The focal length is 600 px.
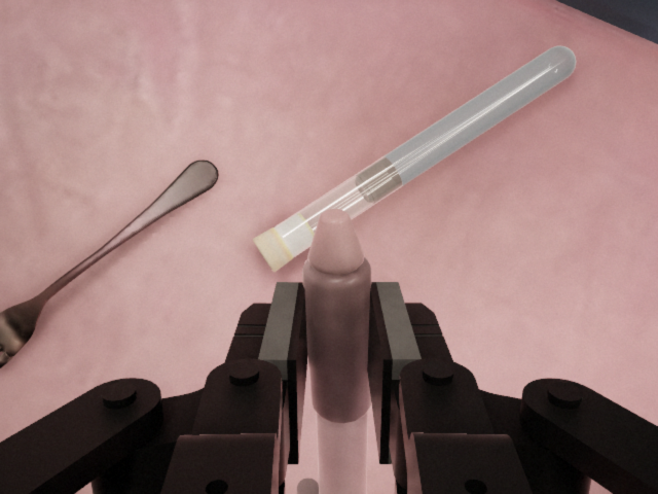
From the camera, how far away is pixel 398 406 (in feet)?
0.32

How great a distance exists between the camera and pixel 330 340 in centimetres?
13.2

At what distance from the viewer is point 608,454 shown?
7.9 centimetres

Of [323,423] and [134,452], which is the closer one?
[134,452]

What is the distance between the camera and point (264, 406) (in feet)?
0.29

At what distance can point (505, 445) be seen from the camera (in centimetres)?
7.3

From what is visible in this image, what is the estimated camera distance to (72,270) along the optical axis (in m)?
0.32

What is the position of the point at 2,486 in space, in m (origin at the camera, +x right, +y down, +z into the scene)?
(-0.040, 0.029, 0.073)

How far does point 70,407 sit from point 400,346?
0.06 meters

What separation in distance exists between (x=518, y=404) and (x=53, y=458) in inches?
2.73

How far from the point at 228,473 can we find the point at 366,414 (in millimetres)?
87

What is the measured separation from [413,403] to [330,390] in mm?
53

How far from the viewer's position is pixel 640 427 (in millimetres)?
84

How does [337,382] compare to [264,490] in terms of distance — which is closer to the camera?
[264,490]

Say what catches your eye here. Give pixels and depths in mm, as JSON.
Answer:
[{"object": "pen", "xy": [328, 278], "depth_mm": 126}, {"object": "fork", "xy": [26, 314], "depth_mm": 316}, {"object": "tube", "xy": [396, 172], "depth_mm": 319}]

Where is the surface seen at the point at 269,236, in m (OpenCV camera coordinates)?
(-0.031, -0.006, 0.313)

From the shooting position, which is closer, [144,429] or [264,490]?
[264,490]

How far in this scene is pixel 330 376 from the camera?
0.452 ft
